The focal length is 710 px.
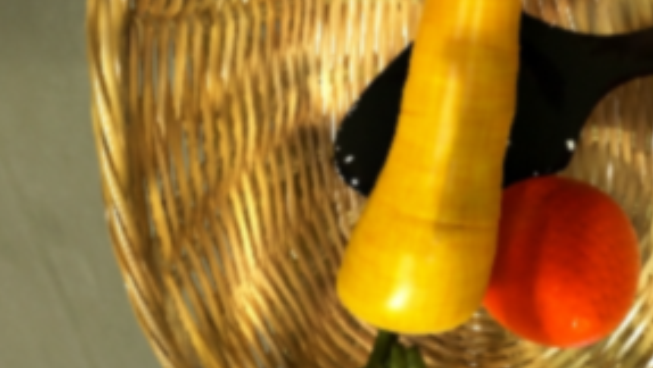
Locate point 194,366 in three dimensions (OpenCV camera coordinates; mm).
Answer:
(-34, 47, 186)

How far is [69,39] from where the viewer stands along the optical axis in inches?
12.98

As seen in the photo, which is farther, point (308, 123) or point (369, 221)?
point (308, 123)

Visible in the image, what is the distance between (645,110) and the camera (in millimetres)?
188

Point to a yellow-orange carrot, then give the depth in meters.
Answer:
(422, 205), 0.166 meters

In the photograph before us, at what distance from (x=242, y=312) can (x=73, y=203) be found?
0.206 metres

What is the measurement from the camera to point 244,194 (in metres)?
0.197

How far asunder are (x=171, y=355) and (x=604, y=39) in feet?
0.425

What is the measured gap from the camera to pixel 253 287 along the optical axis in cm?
20.1

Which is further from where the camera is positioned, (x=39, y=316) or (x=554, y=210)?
(x=39, y=316)

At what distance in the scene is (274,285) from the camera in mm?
208

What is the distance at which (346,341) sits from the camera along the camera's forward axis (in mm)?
217

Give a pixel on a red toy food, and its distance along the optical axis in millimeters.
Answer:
(551, 251), 172 millimeters

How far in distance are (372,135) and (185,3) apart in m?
0.063

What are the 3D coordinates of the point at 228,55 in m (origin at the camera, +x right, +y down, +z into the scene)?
(-0.025, -0.033, 0.182)

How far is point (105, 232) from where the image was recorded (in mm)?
374

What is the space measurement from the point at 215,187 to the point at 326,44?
52 mm

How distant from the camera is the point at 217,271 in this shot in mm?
190

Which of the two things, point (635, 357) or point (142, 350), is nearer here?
point (635, 357)
